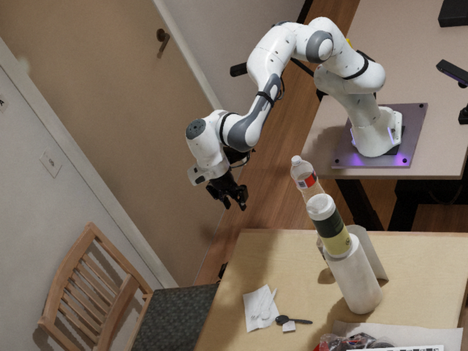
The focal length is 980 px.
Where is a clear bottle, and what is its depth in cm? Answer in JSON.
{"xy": [308, 175], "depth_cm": 276.7}
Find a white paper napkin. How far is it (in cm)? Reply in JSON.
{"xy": [256, 297], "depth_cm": 340.0}
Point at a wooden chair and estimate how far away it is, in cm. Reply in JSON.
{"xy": [122, 300], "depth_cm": 399.4}
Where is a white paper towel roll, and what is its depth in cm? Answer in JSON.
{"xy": [351, 272], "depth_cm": 303.8}
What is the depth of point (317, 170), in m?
3.613
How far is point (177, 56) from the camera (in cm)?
451.9
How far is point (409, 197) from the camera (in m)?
4.273
